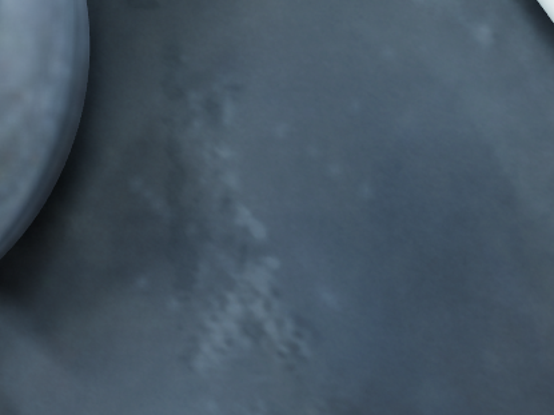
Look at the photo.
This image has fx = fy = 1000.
The z-distance from the camera to pixel (x=433, y=290) is 0.156 m.
From the lens, pixel (x=511, y=294) is about 0.154 m away.
The z-distance from the camera to pixel (x=469, y=407) is 0.152 m.
distance from pixel (x=469, y=407) to pixel (x=227, y=336) is roughly 0.039 m
From where the picture was taken, pixel (x=519, y=350) is about 0.152 m away.
The range from the camera to pixel (x=227, y=336) is 0.161 m.
The camera is separated from pixel (x=118, y=347) by 0.164 m.
Pixel (x=255, y=134) has a depth from the camera of 0.165 m.
